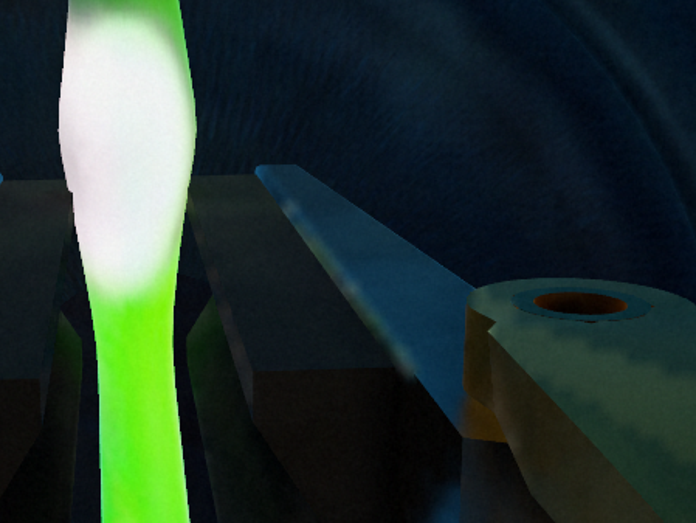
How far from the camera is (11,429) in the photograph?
0.212 ft

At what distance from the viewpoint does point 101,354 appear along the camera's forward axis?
13.0cm

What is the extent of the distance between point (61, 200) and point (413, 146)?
88 mm

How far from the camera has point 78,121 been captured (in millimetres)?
116

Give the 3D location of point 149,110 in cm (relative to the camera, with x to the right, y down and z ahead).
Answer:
(-1.8, -1.4, 11.5)

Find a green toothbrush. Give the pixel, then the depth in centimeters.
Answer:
[126,75], 11.3 centimeters

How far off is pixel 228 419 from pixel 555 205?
4.16 inches

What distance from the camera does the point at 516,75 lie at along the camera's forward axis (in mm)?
196

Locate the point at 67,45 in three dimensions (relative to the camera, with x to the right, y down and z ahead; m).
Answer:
(-0.026, -0.020, 0.114)

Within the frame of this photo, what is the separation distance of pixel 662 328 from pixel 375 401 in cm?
1.8

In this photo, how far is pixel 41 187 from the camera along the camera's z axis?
12.4 cm

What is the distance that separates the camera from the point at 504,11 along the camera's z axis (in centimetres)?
19.7

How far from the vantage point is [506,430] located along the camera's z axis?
53mm

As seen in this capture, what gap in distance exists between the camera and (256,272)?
8.8 centimetres
